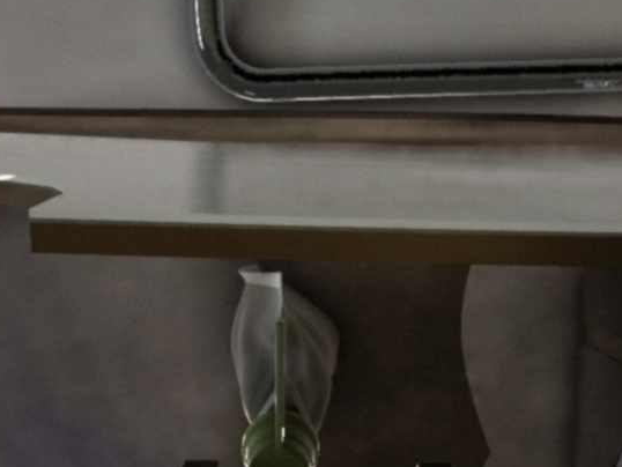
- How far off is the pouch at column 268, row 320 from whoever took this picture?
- The image puts the pouch at column 268, row 320 at a depth of 20.8 cm.
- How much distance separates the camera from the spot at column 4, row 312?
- Relative to the camera, the spot at column 4, row 312 sits at a depth of 29.6 cm.
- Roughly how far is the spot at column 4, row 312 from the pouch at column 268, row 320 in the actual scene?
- Between the spot at column 4, row 312 and the pouch at column 268, row 320, the distance is 13.4 cm.
